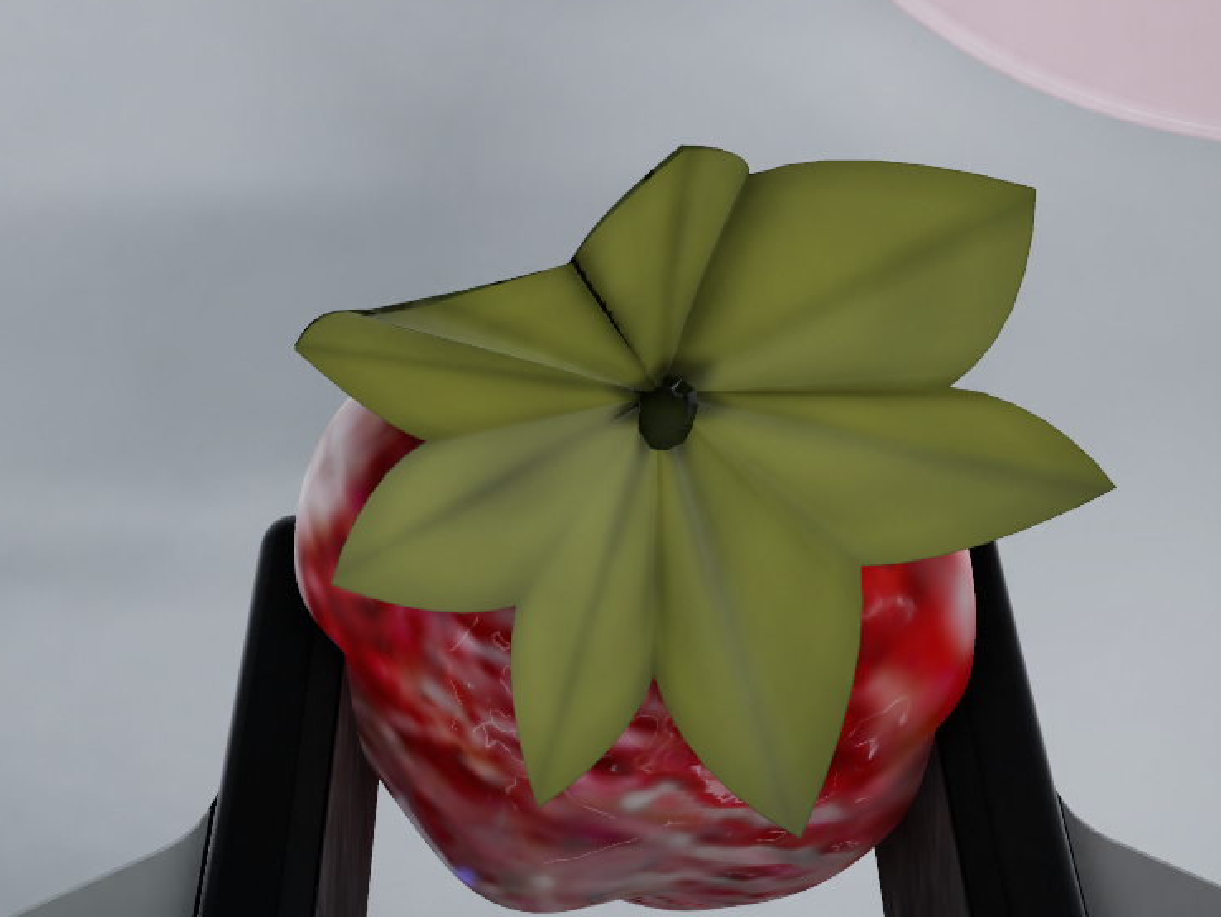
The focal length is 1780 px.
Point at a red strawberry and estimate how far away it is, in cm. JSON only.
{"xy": [619, 547], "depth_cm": 8.7}
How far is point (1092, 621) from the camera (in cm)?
25.5
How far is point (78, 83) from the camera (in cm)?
19.8
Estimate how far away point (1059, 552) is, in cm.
24.5
